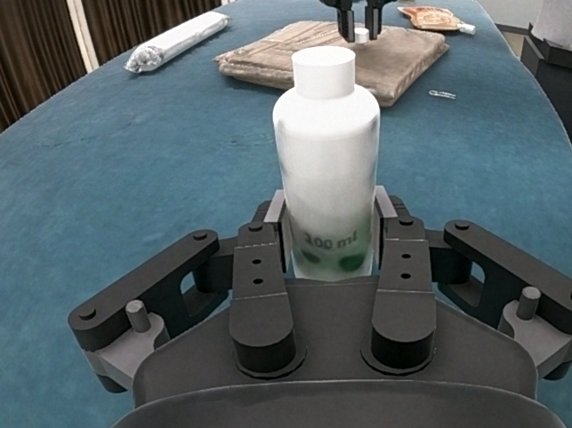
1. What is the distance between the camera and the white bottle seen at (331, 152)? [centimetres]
10.6
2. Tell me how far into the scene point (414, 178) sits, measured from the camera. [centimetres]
22.8
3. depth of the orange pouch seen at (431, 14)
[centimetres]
50.7
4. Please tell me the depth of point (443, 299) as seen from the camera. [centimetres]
15.9
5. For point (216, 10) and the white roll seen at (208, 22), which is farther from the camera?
point (216, 10)
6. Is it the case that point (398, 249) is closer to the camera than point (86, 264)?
Yes.
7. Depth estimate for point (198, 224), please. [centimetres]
22.0
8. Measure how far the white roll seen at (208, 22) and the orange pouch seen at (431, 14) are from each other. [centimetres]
39.8
